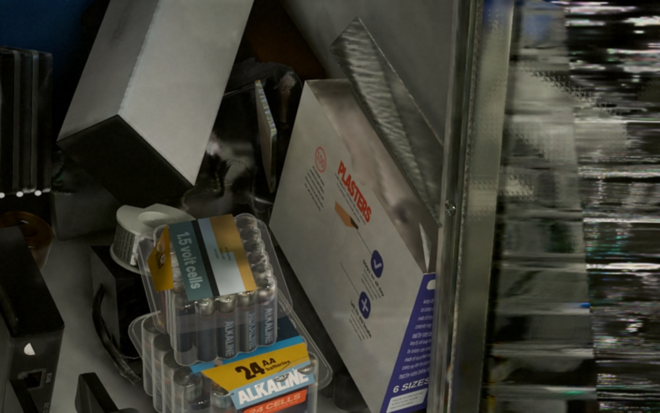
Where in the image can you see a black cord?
[106,338]

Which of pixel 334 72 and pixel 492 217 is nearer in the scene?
pixel 492 217

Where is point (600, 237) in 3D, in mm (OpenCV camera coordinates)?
(121, 14, 884)

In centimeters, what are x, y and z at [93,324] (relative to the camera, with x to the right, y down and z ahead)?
(-13.3, 6.6, 111.4)

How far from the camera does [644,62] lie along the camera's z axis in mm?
823

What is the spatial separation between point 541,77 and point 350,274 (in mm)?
215

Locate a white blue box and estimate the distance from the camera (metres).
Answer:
(361, 219), 0.991 metres

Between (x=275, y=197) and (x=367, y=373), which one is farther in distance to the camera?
(x=275, y=197)

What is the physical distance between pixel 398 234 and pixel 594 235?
11.2cm

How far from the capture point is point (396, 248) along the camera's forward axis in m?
0.960

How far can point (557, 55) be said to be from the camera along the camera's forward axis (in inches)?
32.31

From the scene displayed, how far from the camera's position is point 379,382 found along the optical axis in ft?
3.248

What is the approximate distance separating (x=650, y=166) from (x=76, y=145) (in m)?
0.332

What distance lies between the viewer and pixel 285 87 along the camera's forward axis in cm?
109.5

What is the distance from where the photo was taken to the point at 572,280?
0.901 m

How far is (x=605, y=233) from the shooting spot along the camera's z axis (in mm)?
883

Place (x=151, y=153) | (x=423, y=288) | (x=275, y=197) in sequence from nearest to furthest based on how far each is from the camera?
(x=423, y=288) < (x=151, y=153) < (x=275, y=197)

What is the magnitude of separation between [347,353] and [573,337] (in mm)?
143

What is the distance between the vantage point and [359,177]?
99.7cm

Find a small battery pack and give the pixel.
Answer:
(229, 271)
